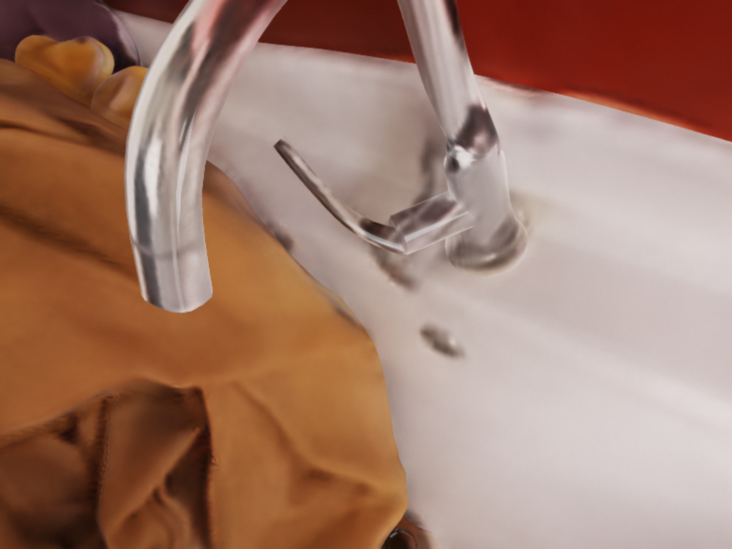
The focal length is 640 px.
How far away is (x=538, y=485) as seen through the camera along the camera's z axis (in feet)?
1.268

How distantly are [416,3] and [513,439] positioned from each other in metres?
0.257

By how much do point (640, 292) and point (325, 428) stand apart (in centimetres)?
19.8

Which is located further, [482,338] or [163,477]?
[482,338]

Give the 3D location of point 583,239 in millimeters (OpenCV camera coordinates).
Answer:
(121, -19, 358)

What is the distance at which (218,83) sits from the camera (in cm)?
16.2

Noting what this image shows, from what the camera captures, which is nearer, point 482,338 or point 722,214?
point 722,214

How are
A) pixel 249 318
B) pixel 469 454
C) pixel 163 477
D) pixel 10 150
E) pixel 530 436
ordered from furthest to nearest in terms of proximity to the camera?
1. pixel 469 454
2. pixel 530 436
3. pixel 249 318
4. pixel 163 477
5. pixel 10 150

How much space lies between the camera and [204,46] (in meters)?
0.162

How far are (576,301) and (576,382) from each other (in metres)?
0.043

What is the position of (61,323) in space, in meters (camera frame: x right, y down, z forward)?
(-0.137, 0.022, 0.291)

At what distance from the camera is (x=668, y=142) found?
12.13 inches

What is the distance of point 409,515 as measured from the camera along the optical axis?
434mm

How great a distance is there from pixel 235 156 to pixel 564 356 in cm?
27.2

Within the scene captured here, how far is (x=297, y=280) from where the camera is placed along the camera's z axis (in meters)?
0.389

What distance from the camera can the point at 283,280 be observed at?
0.378 m

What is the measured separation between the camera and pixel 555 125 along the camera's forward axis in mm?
333

